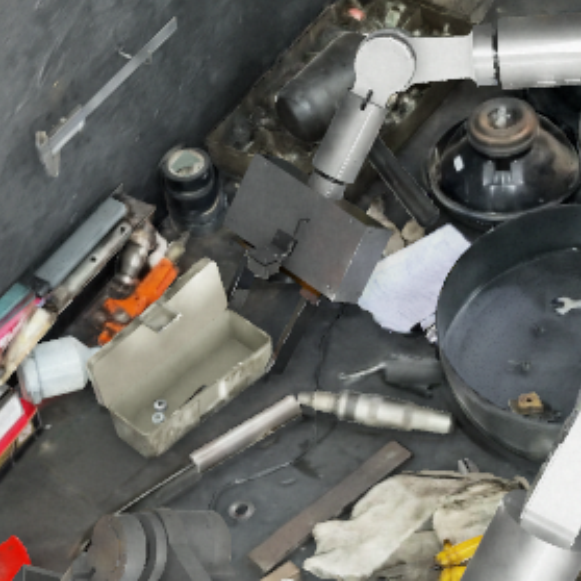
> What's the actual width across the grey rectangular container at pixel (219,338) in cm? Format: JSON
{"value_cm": 17}
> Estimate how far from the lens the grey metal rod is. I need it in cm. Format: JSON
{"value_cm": 258}
